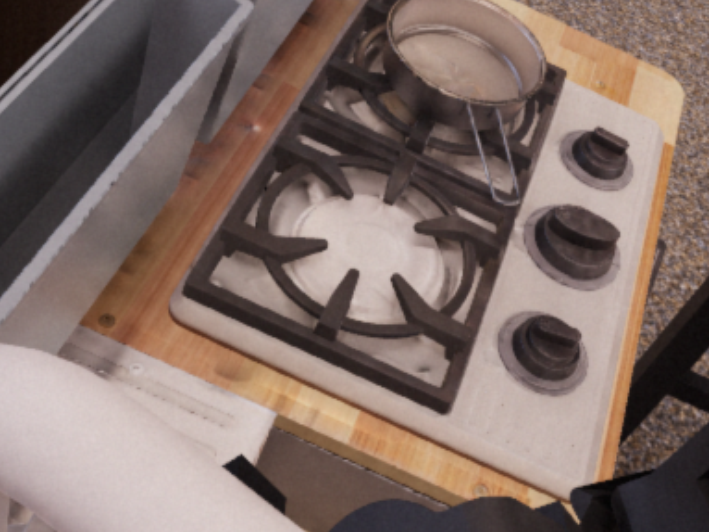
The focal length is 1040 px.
Please tell me the depth of the point at column 393, row 340 as seen from the camera. [mm] Leave out the unit.

512

Is the camera more than 1000 mm away from the stove knob @ column 578, row 228?

no

what is distance of the tap spout @ column 136, row 494 to the camera
[mm] Leave out the unit.

186

Is the point at column 326, row 416 or the point at column 393, row 54 the nearer one?

point at column 326, row 416

Camera distance of the point at column 402, row 523? [mm] Leave out the unit.

299

